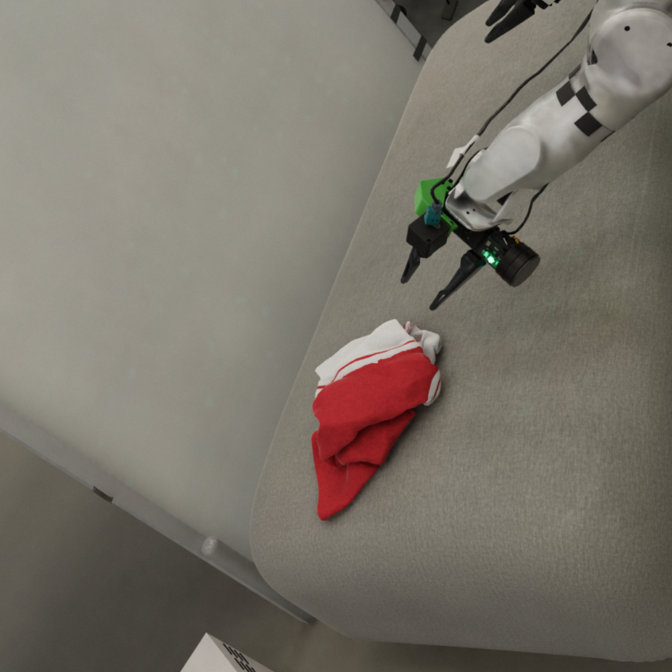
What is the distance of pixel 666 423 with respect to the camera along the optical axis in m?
0.849

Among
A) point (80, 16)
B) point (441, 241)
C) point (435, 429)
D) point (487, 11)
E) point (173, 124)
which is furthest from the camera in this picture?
point (487, 11)

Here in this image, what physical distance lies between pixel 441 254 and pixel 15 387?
60.2 centimetres

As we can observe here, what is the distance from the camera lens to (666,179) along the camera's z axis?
1014 mm

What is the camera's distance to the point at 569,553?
0.807 meters

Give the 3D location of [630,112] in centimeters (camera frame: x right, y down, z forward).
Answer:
(25.7, -19.5, 75.0)

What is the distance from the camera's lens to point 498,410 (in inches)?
35.64

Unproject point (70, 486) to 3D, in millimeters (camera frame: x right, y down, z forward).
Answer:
(-729, 413, 2405)

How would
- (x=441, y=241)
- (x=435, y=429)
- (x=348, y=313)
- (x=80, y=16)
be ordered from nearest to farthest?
(x=441, y=241)
(x=435, y=429)
(x=348, y=313)
(x=80, y=16)

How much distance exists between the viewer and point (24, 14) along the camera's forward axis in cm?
125.4

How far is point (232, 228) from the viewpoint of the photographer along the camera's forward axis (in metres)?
1.463

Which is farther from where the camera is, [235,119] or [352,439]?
[235,119]

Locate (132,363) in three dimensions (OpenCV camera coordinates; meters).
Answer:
(-0.305, 0.041, 1.309)

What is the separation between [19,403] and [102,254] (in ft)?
0.826

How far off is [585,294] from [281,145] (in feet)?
2.571

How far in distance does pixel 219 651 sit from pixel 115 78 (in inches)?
34.82

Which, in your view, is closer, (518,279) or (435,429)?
(518,279)

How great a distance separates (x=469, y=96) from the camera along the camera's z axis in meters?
1.341

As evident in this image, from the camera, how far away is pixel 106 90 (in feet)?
4.364

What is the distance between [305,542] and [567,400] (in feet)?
1.203

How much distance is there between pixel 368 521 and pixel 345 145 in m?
0.904

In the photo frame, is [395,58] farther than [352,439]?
Yes

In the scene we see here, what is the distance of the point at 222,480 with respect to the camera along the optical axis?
1393 mm
